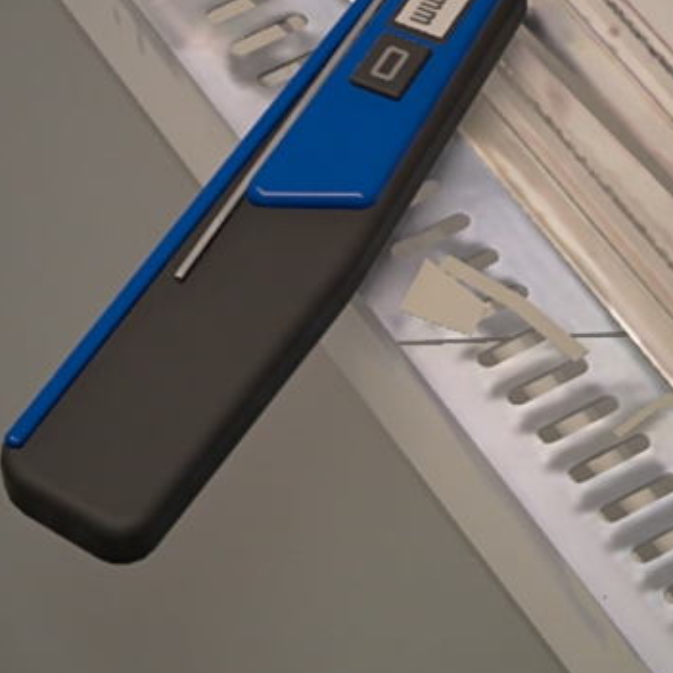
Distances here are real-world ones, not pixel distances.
The distance of the spot at pixel (48, 438) from the spot at pixel (50, 489) is about 1.2 cm.
A straight line from the spot at pixel (384, 315) to the spot at pixel (453, 23) would be 6.8 cm long.
The spot at pixel (278, 10) has a depth from the camera of 75.2 cm.
From where the picture was taken, the spot at pixel (48, 438) is about 66.6 cm away.
